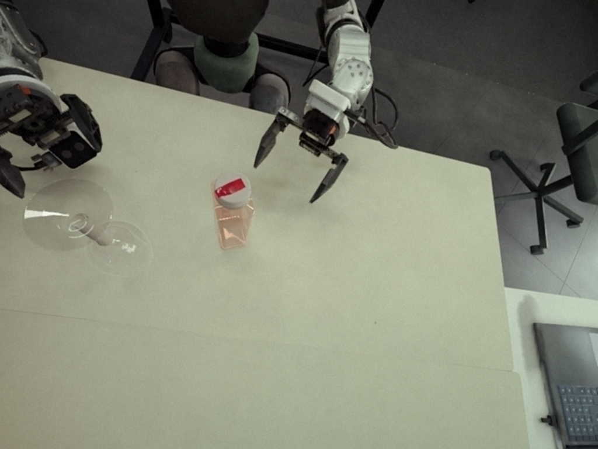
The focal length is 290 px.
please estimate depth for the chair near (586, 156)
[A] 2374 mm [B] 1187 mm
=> B
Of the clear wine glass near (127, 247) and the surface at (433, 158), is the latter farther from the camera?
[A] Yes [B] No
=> A
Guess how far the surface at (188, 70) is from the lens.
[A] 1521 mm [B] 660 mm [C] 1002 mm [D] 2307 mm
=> B
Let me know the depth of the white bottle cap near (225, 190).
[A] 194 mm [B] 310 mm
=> B
